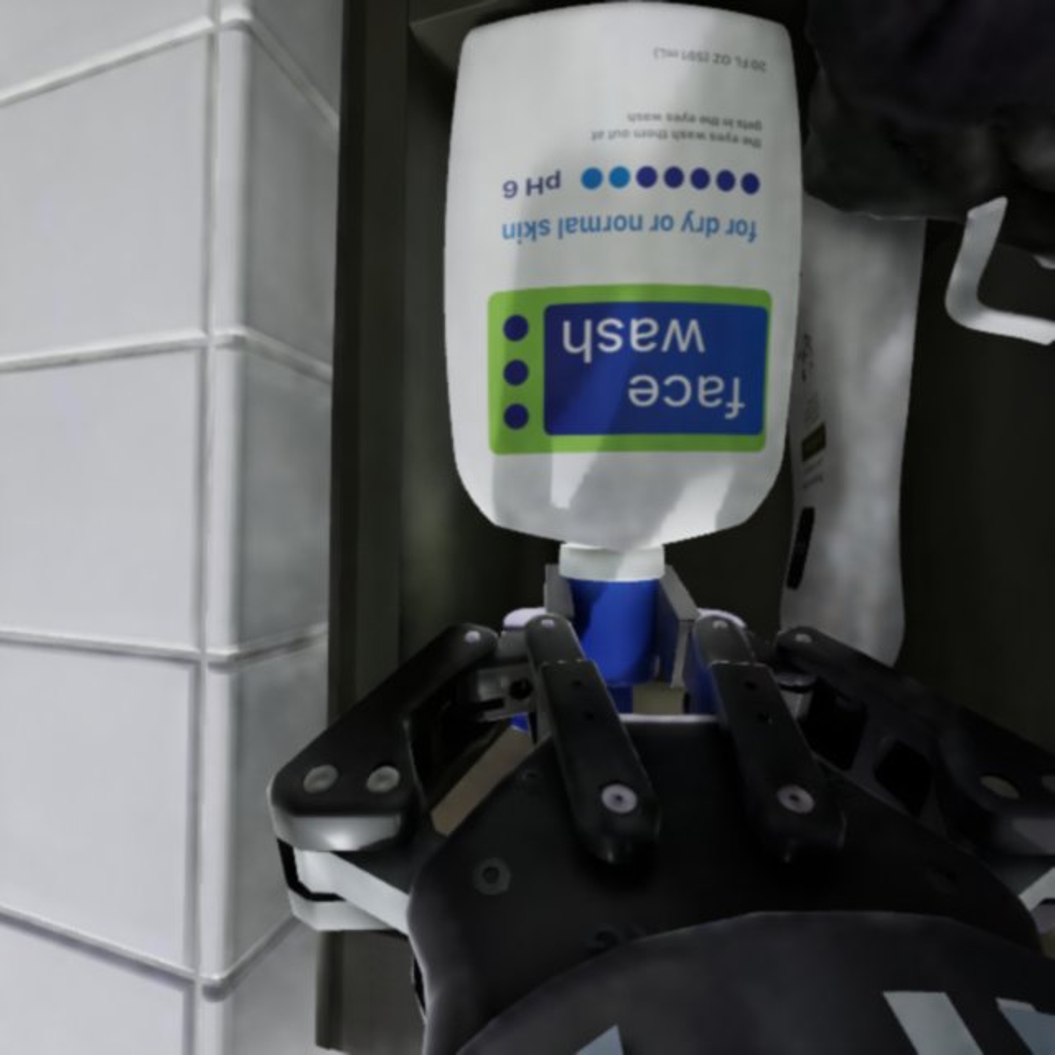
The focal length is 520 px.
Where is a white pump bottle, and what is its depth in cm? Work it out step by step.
Location: (666, 246)
Edges: (445, 291), (797, 291)
Apparent size = 797 - 445 = 352 px
True size ~ 9.5 cm
Distance from the camera = focal length * true size / apparent size = 520 * 9.5 / 352 = 14.0 cm
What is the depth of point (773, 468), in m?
0.145
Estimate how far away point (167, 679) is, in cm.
12.4
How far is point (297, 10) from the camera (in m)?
0.138
